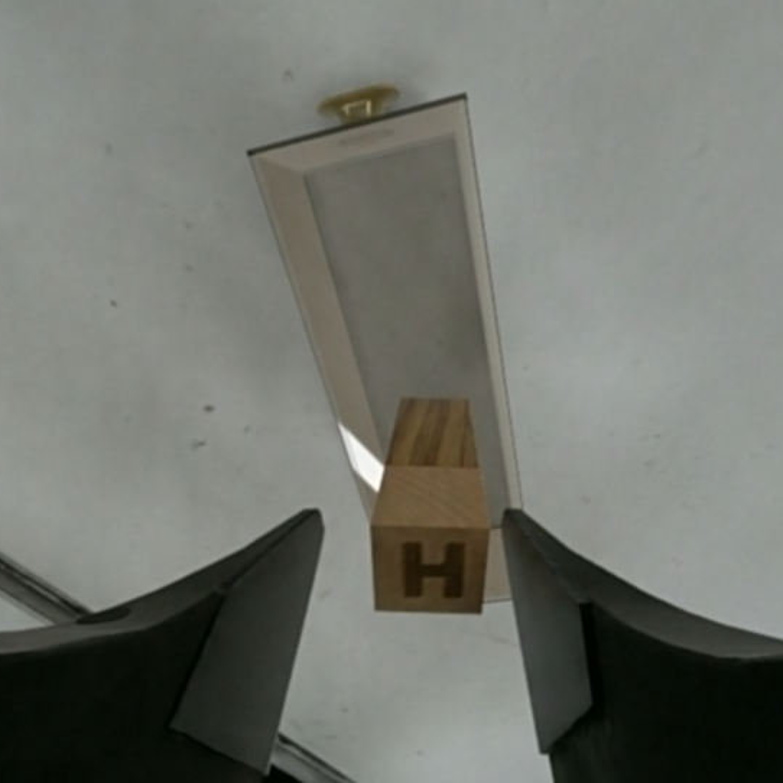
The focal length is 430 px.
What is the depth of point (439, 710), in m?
0.38
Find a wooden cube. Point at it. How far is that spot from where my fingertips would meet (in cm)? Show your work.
Where the fingertips would meet: at (410, 504), depth: about 13.8 cm
Wooden cube: at (439, 542), depth: about 10.7 cm
Forward = object depth - fingertip depth = 10.7 - 13.8 = -3.1 cm
Right of the fingertips: about 0.8 cm
Down from the fingertips: about 0.5 cm
Distance = sqrt(forward^2 + right^2 + down^2) = sqrt((-3.1)^2 + 0.8^2 + 0.5^2) = 3.2 cm
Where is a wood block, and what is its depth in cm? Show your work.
Position in the image: (444, 422)
Opposite edges: (393, 431), (473, 433)
Span in pixels = sqrt((473 - 393)^2 + (433 - 431)^2) = 80 px
True span: about 2.8 cm
Distance from the camera = focal length * true span / span in pixels = 430 * 2.8 / 80 = 15.1 cm
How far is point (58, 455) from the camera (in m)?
0.28
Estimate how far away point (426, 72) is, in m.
0.19
